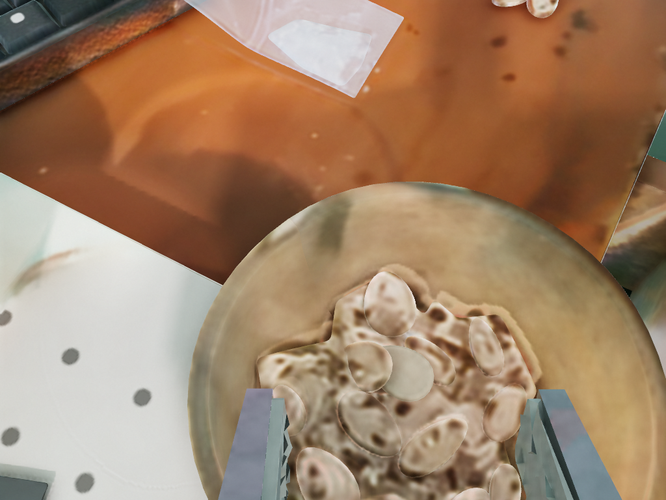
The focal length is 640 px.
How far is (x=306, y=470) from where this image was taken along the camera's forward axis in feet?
0.470

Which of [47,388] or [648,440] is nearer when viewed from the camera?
[648,440]

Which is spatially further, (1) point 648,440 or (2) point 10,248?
(2) point 10,248

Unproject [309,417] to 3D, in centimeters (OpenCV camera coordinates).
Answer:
(-0.5, 3.9, 14.9)

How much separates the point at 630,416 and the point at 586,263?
1.39 inches

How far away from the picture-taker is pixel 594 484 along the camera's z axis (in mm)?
91

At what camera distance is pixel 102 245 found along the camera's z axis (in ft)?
0.660

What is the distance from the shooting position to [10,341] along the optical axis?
187 millimetres

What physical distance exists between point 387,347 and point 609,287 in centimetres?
5.4

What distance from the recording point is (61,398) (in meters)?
0.179

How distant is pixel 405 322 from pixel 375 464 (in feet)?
0.121

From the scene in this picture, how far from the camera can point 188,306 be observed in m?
0.191

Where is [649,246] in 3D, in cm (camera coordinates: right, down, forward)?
(16.3, -0.2, 33.0)

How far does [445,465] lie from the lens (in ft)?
0.497

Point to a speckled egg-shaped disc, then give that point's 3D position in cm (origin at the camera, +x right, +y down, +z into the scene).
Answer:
(390,299), at (1.5, 1.3, 16.8)

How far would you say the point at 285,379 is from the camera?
0.154 m

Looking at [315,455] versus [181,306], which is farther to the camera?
[181,306]

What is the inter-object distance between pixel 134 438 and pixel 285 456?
8.9cm
